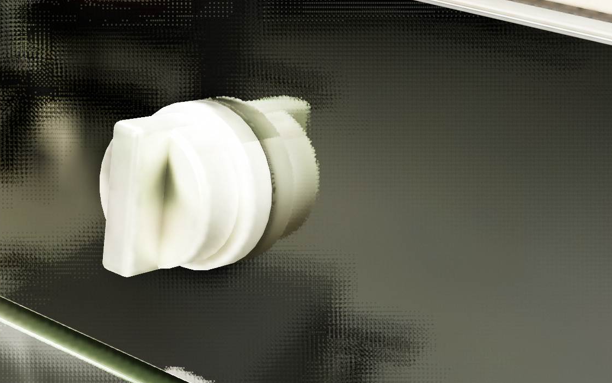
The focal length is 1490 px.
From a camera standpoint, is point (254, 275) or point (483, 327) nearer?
point (483, 327)

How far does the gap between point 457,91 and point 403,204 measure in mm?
32

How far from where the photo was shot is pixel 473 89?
34.4 cm

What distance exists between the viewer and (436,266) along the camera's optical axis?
1.173 ft

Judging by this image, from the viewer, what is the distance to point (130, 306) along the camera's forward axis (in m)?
0.426

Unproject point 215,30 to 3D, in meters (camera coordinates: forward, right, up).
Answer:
(0.391, -0.024, 0.042)

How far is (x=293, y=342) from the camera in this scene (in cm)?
38.9

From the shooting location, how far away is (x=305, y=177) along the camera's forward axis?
0.379 metres

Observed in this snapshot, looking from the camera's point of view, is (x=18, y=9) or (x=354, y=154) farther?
(x=18, y=9)

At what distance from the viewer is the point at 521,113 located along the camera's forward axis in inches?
13.26

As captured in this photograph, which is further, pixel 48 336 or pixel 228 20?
pixel 48 336

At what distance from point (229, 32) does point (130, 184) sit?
0.050 meters

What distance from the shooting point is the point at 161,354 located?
0.421 metres

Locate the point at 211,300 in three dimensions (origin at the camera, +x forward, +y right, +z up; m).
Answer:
(0.406, -0.026, -0.030)

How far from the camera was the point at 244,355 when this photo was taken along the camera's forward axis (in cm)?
40.1

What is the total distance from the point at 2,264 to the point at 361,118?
148 millimetres
